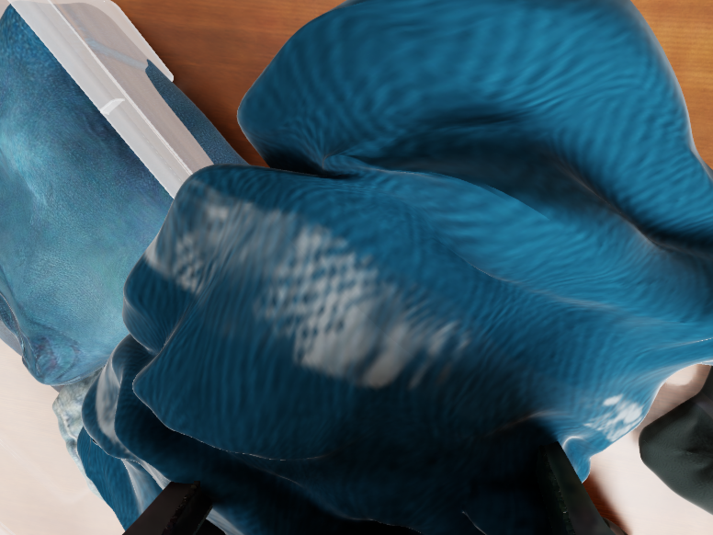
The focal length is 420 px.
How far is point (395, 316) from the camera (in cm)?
8.2
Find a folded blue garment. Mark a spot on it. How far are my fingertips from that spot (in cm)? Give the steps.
Where the fingertips would meet: at (381, 429), depth ~ 12.3 cm
Folded blue garment: at (356, 411), depth ~ 8.4 cm
Forward = object depth - fingertip depth = 8.4 - 12.3 = -3.9 cm
Right of the fingertips ~ -0.3 cm
Down from the fingertips ~ -1.3 cm
Distance = sqrt(forward**2 + right**2 + down**2) = sqrt((-3.9)**2 + (-0.3)**2 + (-1.3)**2) = 4.1 cm
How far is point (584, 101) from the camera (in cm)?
7.4
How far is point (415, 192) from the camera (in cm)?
7.1
